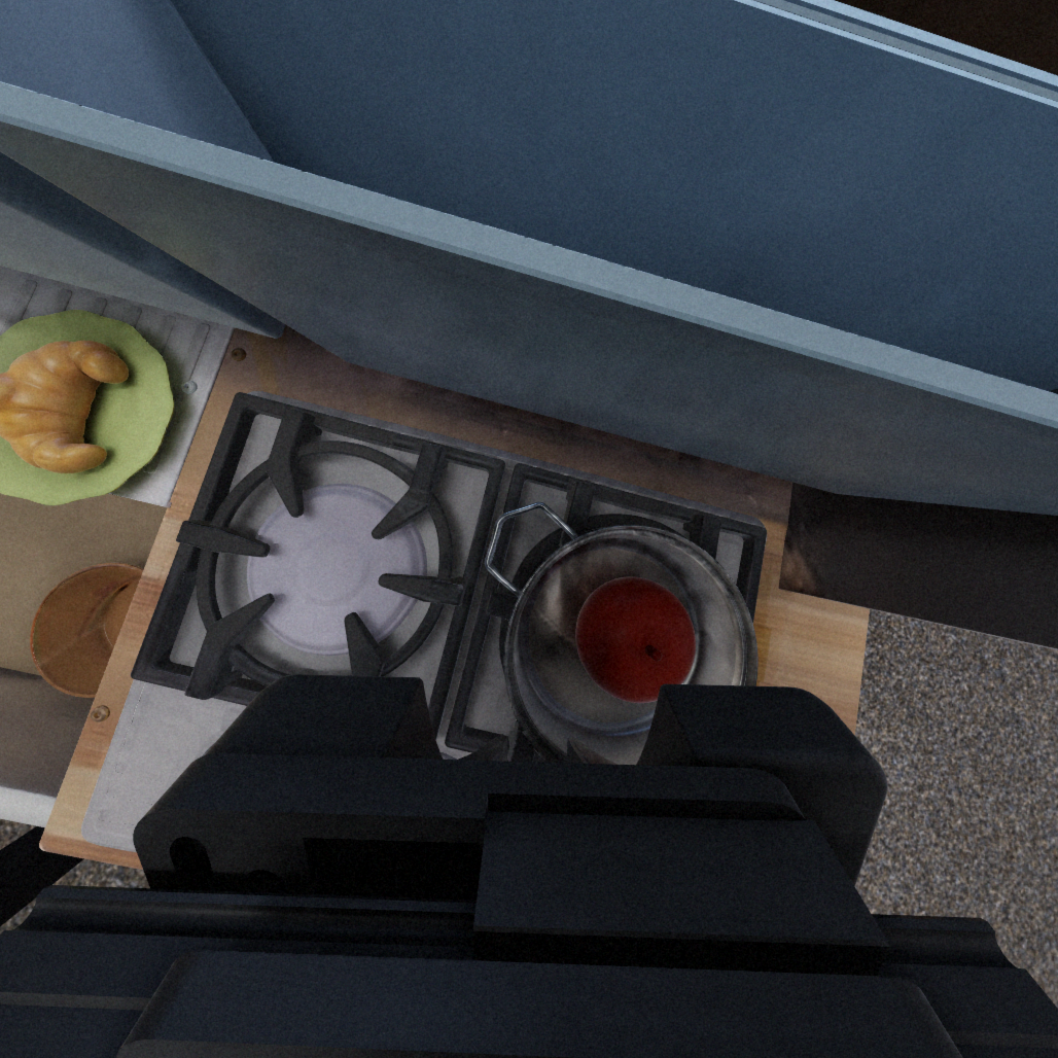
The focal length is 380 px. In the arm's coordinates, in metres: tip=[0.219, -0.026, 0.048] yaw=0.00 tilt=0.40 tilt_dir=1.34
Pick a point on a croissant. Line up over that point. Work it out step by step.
Croissant: pixel (53, 434)
Spot straight below the gripper: (536, 739)
Offset right in the image ~ -0.224 m
Offset up in the image ~ 0.117 m
Image right, in the arm's axes = (cos(yaw), sin(yaw)) = (cos(0.00), sin(0.00)) = (1.000, 0.000)
Image up, in the arm's axes = (-sin(yaw), cos(yaw)) = (0.000, 1.000)
Move = offset right * image right + offset up * image up = -0.224 * (1.000, 0.000) + 0.117 * (0.000, 1.000) = (-0.224, 0.117) m
New position = tip + move = (0.219, -0.026) + (-0.224, 0.117) = (-0.005, 0.091) m
Distance to move = sqrt((-0.224)**2 + 0.117**2) = 0.253 m
Lined up before moving (within 0.02 m)? 0.253 >= 0.02, so no
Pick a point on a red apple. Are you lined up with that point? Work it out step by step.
Red apple: pixel (625, 650)
Spot straight below the gripper: (536, 739)
Offset right in the image ~ 0.030 m
Offset up in the image ~ 0.035 m
Image right, in the arm's axes = (cos(yaw), sin(yaw)) = (cos(0.00), sin(0.00)) = (1.000, 0.000)
Image up, in the arm's axes = (-sin(yaw), cos(yaw)) = (0.000, 1.000)
Move = offset right * image right + offset up * image up = 0.030 * (1.000, 0.000) + 0.035 * (0.000, 1.000) = (0.030, 0.035) m
New position = tip + move = (0.219, -0.026) + (0.030, 0.035) = (0.249, 0.009) m
Distance to move = sqrt(0.030**2 + 0.035**2) = 0.046 m
Lined up (within 0.02 m)? 0.046 >= 0.02, so no
